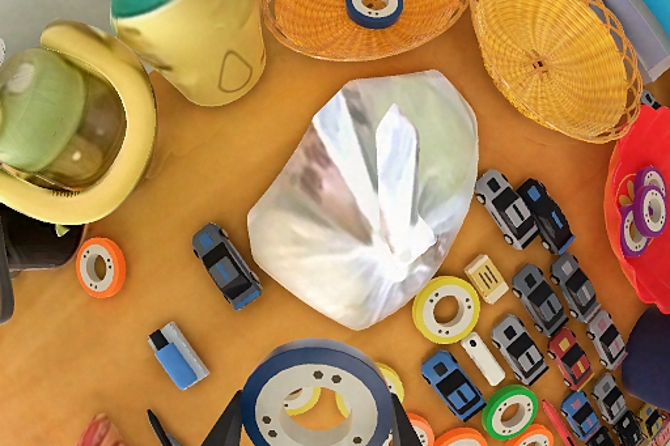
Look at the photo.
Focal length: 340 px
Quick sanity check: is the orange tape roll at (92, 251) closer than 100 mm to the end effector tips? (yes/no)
No.
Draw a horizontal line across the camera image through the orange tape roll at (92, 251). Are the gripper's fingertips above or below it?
Below.
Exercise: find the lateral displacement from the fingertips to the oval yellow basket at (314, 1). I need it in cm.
1.4 cm to the left.
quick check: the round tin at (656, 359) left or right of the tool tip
Right.
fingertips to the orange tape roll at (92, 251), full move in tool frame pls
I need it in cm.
20.7 cm to the left, 3.4 cm down, 13.5 cm forward.
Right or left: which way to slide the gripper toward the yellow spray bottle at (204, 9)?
Left.
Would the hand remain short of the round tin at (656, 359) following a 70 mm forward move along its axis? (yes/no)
No.
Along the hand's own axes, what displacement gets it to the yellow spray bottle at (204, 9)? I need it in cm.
6.7 cm to the left, 13.6 cm up, 12.1 cm forward.
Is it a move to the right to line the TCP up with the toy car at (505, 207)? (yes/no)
Yes.
